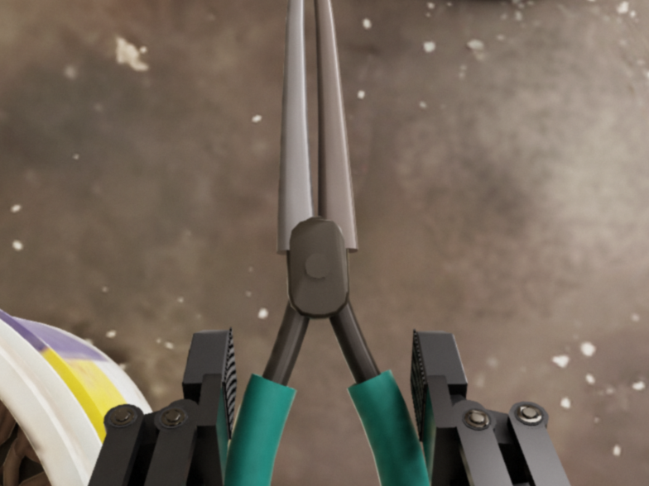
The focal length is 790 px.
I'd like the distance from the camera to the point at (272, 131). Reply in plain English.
16.0 inches, roughly.
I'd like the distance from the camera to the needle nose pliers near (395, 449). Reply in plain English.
6.9 inches, roughly.
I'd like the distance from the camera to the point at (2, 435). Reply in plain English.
12.3 inches, roughly.
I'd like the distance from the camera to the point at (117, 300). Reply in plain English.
15.5 inches, roughly.
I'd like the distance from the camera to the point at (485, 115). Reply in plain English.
16.1 inches, roughly.
